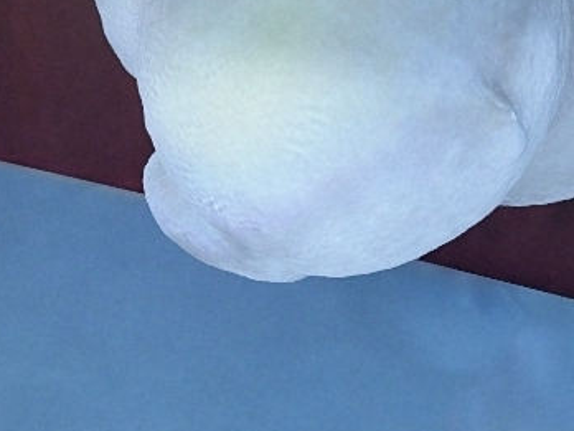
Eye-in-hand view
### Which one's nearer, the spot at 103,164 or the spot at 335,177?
the spot at 335,177

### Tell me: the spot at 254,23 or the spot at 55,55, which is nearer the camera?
the spot at 254,23

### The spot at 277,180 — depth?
~148 millimeters

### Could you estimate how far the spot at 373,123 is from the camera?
~140 millimeters

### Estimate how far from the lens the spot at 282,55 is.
~139 millimeters

